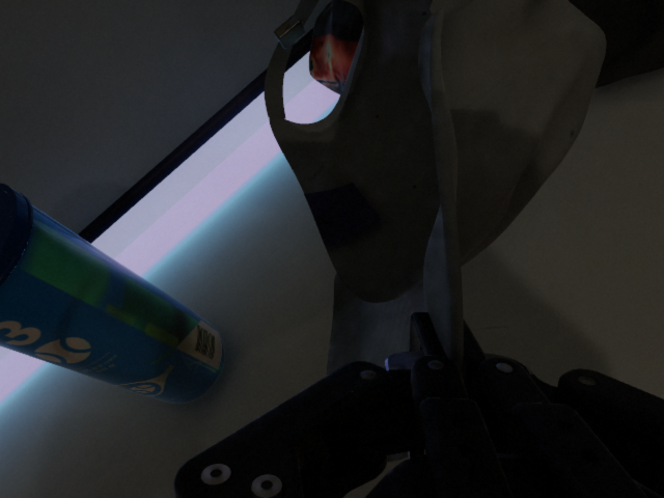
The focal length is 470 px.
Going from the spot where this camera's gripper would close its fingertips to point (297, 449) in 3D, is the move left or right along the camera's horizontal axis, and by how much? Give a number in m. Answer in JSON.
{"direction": "left", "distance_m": 0.044}

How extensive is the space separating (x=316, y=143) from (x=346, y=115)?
0.03 m

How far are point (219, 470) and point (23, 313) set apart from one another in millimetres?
204

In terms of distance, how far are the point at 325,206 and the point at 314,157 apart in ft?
0.14

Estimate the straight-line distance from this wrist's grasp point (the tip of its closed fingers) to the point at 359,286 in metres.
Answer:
0.13

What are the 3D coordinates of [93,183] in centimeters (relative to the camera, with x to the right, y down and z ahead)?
(-22.9, -6.3, 44.7)

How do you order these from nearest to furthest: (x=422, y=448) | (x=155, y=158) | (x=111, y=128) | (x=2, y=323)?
(x=422, y=448) → (x=2, y=323) → (x=111, y=128) → (x=155, y=158)

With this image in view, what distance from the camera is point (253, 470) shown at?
3.36 inches

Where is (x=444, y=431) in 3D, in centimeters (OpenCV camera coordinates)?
(2.2, 3.5, 9.1)

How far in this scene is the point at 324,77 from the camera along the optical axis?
0.49m

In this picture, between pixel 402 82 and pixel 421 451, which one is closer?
pixel 421 451

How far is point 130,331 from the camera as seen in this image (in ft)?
0.96

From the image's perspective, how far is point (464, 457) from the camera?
3.30 inches

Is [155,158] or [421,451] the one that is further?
[155,158]

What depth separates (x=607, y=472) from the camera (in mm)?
82

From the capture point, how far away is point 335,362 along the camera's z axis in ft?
0.82

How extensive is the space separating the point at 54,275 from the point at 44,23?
9.06 inches

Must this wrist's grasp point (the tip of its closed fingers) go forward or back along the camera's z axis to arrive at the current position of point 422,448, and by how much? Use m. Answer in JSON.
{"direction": "back", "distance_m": 0.070}

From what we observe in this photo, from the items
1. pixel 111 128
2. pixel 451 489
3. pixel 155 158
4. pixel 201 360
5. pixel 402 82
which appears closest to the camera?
pixel 451 489

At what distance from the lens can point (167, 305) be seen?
33.0 cm

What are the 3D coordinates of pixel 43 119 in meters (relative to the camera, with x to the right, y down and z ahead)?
(-0.243, -0.109, 0.391)

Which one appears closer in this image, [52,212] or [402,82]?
[402,82]

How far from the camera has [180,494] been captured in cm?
8.1

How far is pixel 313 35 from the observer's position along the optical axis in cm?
48.6

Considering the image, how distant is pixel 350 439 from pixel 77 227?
0.43 meters

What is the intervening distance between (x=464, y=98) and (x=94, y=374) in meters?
0.27

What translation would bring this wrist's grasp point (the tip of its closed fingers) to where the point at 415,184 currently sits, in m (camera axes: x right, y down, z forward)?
(0.023, -0.079, 0.171)
